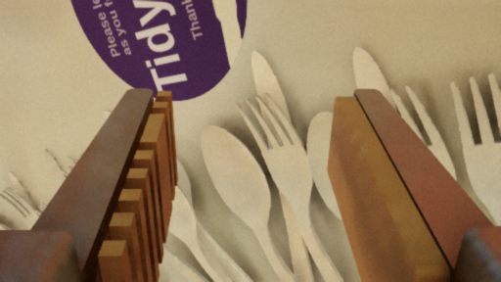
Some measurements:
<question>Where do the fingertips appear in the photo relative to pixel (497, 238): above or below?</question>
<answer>Above.</answer>
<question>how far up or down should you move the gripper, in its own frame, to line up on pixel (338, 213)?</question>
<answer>Down: 9.6 centimeters.</answer>
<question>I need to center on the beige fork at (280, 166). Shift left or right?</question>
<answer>Right.</answer>
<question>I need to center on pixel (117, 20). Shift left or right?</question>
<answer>Left.</answer>
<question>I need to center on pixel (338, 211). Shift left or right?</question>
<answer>Right.</answer>
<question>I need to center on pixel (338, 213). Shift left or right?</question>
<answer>Right.</answer>
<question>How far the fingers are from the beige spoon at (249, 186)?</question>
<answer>17.4 centimeters.</answer>
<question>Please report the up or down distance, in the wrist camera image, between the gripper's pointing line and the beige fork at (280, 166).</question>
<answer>Down: 8.5 centimeters.</answer>
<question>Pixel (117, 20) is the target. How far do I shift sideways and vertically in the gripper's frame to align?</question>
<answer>Left: 6.6 centimeters and down: 2.9 centimeters.</answer>
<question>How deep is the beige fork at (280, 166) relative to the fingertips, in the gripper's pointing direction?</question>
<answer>12.6 centimeters.</answer>
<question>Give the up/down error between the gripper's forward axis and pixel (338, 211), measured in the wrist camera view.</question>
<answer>Down: 9.6 centimeters.</answer>
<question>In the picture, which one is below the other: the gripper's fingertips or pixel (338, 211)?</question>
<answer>Pixel (338, 211).</answer>
